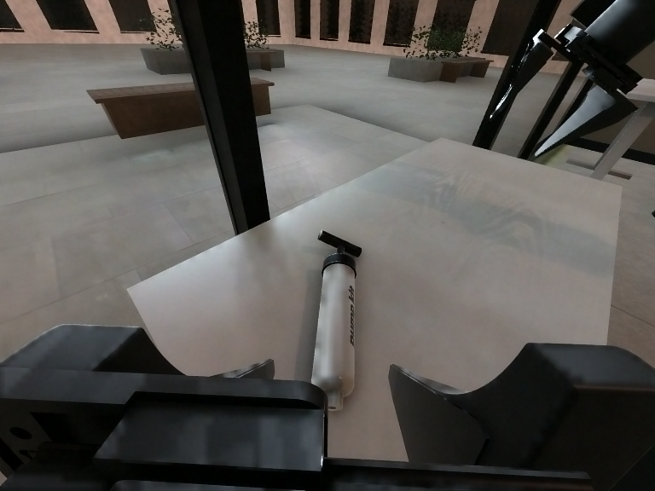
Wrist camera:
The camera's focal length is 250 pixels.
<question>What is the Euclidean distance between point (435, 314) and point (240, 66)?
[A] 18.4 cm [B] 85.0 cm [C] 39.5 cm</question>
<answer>C</answer>
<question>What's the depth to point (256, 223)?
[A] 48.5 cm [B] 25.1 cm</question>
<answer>A</answer>
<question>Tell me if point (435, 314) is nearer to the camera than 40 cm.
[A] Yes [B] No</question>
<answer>A</answer>
